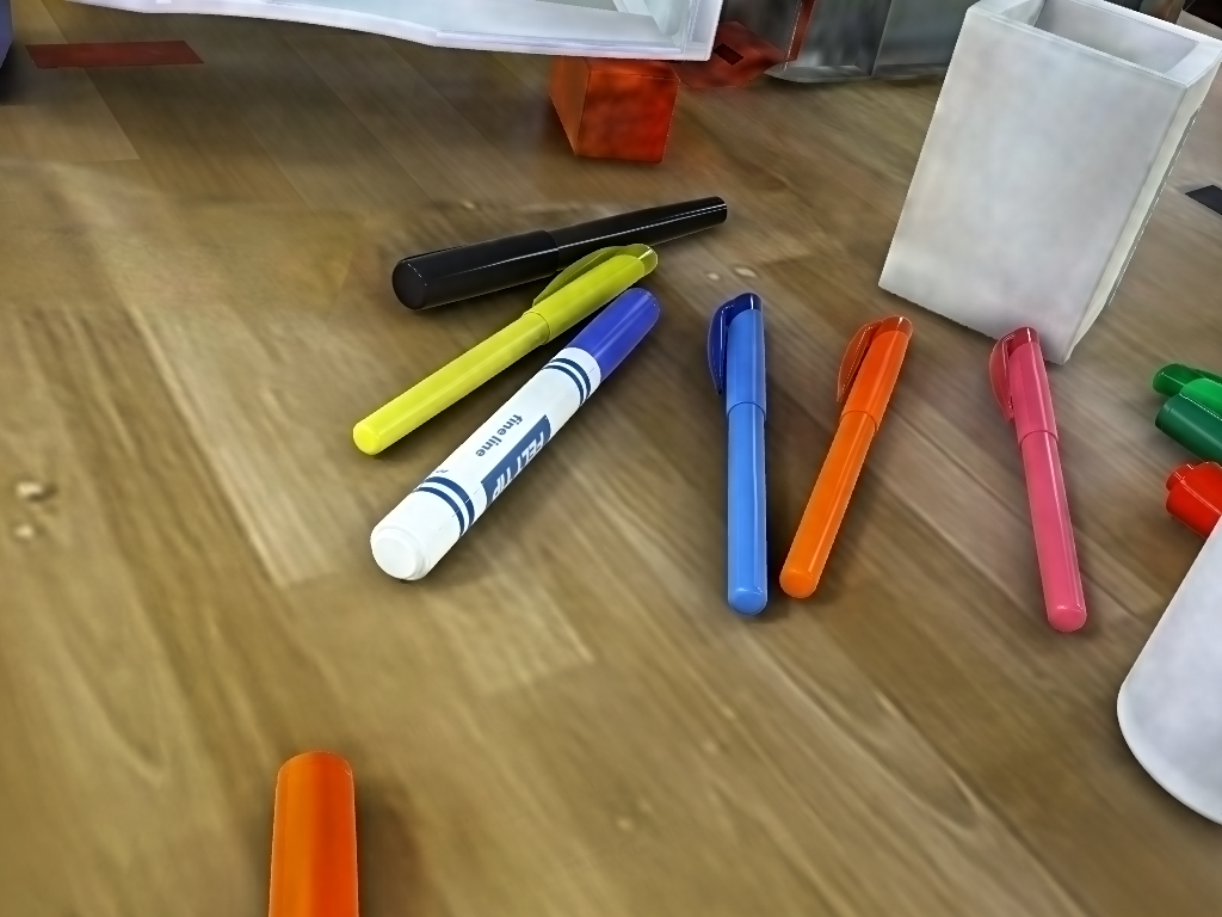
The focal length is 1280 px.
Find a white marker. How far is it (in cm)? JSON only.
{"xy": [438, 503], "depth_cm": 28.0}
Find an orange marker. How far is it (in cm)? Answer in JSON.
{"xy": [800, 561], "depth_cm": 29.4}
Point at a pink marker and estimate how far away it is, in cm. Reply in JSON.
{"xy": [1067, 615], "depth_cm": 30.1}
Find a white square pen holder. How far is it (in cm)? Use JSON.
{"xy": [1087, 124], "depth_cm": 37.7}
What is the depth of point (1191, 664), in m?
0.26
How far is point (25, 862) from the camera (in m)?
0.21
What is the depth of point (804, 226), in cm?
46.6
